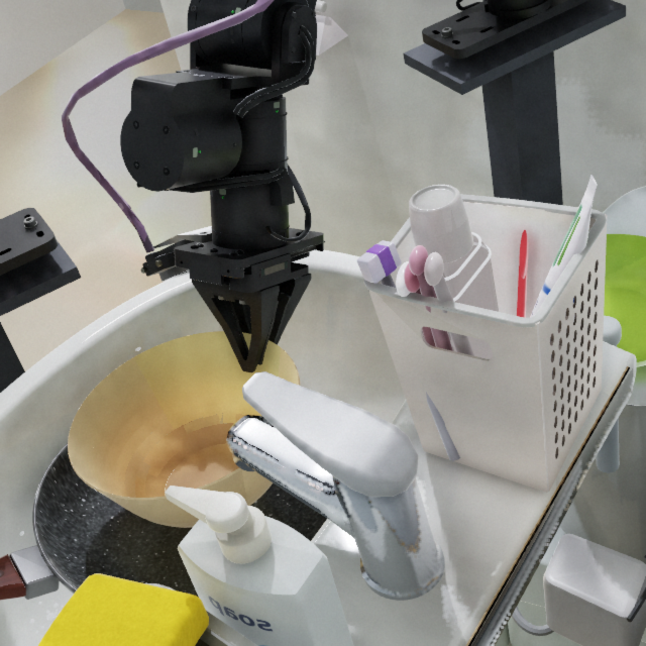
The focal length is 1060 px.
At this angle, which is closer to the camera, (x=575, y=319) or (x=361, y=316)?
(x=575, y=319)

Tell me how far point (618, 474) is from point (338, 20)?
80.9 centimetres

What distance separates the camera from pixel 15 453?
812mm

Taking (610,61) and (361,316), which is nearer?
(361,316)

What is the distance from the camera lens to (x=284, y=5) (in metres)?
0.703

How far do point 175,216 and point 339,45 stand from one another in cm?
113.9

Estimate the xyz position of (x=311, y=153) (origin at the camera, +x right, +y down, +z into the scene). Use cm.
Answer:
(-1.9, -27.6, 172.4)

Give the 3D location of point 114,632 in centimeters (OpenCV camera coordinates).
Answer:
(-9.6, 14.2, 48.6)

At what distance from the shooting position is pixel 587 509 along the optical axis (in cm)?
110.3

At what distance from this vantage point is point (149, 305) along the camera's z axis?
876 millimetres

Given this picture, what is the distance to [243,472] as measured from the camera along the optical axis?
701mm

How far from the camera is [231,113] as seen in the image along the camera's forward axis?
0.709 m

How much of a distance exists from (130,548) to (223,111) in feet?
1.081

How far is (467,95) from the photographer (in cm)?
147.5

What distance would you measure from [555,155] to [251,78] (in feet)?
1.844

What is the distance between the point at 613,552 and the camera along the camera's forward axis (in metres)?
1.003

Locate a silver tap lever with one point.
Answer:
(366, 461)

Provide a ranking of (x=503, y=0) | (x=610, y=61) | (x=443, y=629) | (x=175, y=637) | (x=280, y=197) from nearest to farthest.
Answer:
(x=175, y=637), (x=443, y=629), (x=280, y=197), (x=503, y=0), (x=610, y=61)
